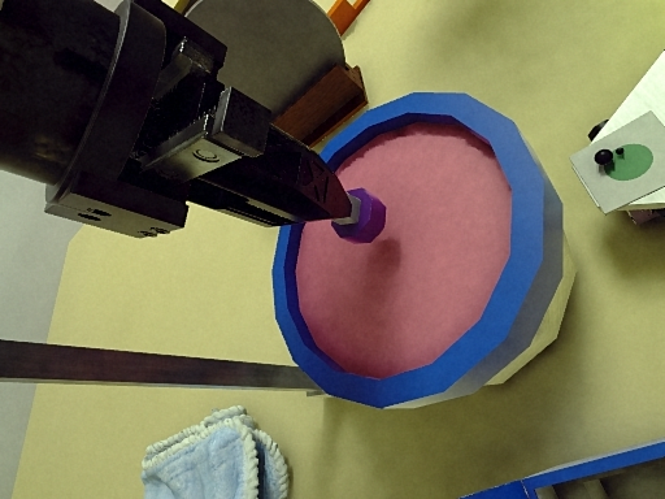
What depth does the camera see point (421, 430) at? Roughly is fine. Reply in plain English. About 24 cm from the camera.
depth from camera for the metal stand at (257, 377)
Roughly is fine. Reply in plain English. Depth: 23 cm.
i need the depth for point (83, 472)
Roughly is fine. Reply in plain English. Somewhere near 56 cm.
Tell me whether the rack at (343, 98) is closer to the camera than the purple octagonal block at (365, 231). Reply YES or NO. NO
